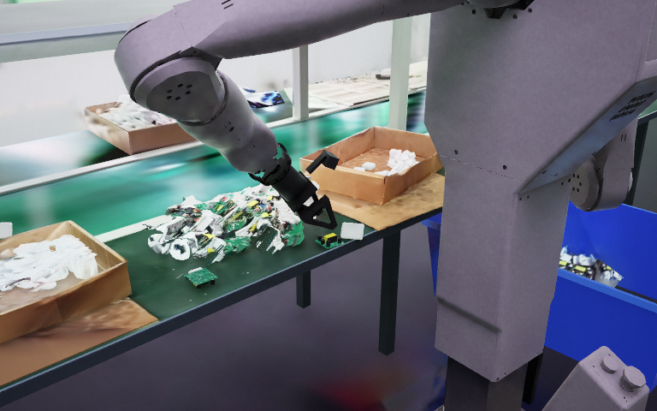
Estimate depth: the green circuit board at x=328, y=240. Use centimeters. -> 141
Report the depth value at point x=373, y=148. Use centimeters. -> 201
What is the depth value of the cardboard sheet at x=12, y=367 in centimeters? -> 102
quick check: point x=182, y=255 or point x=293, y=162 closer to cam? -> point x=182, y=255
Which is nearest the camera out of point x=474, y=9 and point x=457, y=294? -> point x=474, y=9
